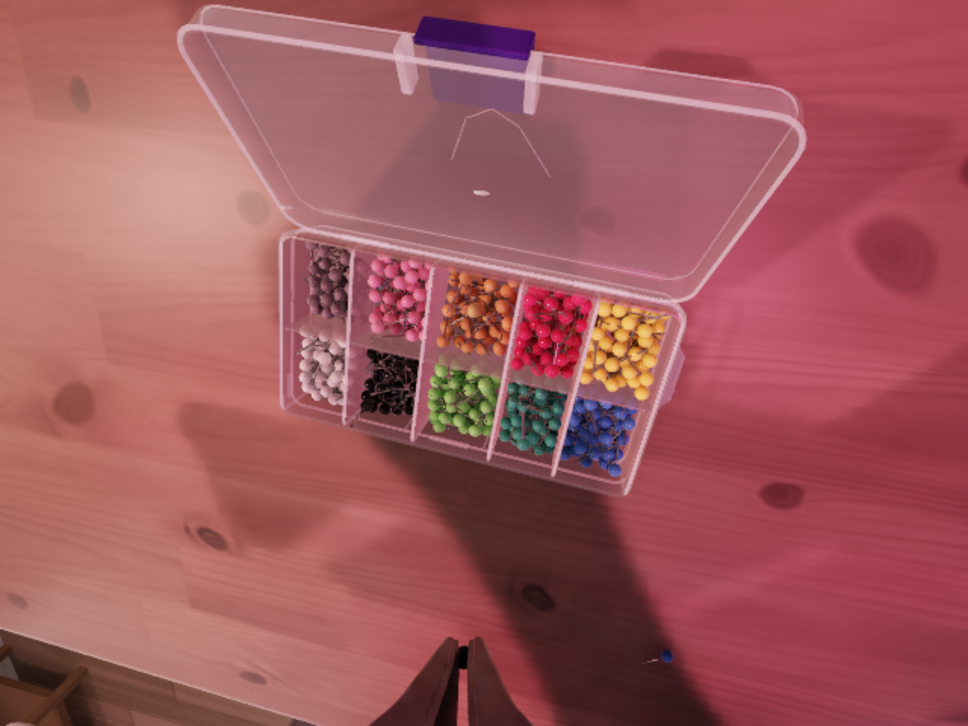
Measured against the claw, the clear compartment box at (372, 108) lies left.
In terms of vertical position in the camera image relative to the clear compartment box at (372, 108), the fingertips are further down.
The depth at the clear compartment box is 10.2 cm.
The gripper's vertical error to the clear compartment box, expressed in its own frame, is 10.9 cm up.
